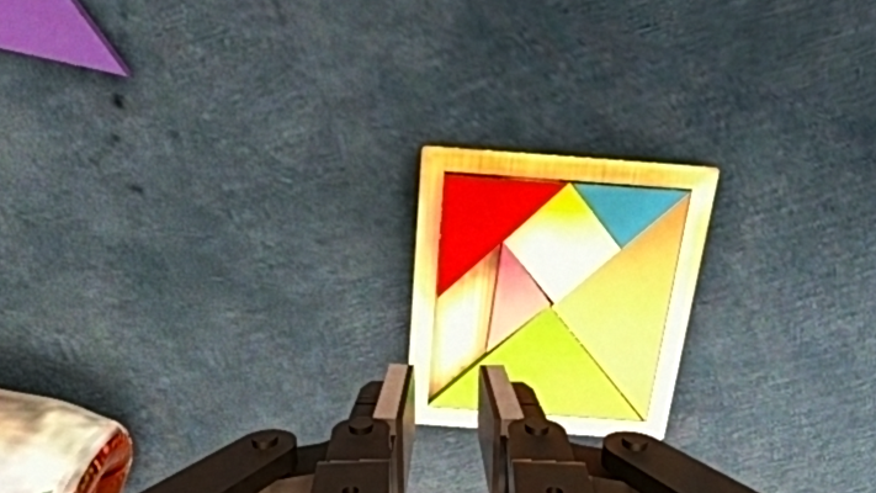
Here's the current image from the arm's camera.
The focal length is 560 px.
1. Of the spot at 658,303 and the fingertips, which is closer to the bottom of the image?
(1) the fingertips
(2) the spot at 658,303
(1) the fingertips
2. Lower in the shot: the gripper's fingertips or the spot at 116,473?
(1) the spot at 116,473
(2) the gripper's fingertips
(1) the spot at 116,473
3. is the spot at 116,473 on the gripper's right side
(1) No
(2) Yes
(1) No
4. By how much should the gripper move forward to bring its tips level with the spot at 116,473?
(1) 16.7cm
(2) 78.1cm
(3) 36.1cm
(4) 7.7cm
(4) 7.7cm
